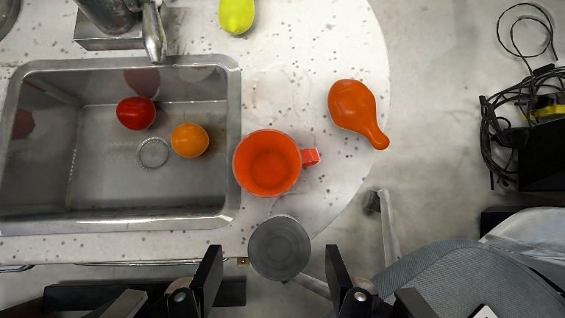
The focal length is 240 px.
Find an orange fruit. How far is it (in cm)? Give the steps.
Position in the image: (197, 138)
Endpoints: (189, 123), (189, 157)
Apparent size = 157 - 123 = 34 px
Actual size: about 4.1 cm
Depth = focal length * actual size / apparent size = 240 * 4.1 / 34 = 28.9 cm
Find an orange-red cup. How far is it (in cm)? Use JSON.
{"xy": [270, 157], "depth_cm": 23.4}
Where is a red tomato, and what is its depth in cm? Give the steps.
Position in the image: (131, 112)
Endpoints: (136, 96), (136, 130)
Apparent size = 130 - 96 = 34 px
Actual size: about 4.2 cm
Depth = focal length * actual size / apparent size = 240 * 4.2 / 34 = 29.6 cm
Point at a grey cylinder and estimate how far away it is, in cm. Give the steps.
Position in the image: (271, 244)
Endpoints: (257, 271), (302, 226)
Apparent size = sqrt((302 - 257)^2 + (271 - 226)^2) = 64 px
Actual size: about 4.3 cm
Depth = focal length * actual size / apparent size = 240 * 4.3 / 64 = 16.1 cm
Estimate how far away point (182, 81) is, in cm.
28.2
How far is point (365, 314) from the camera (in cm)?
9.5
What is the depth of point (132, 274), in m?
0.74
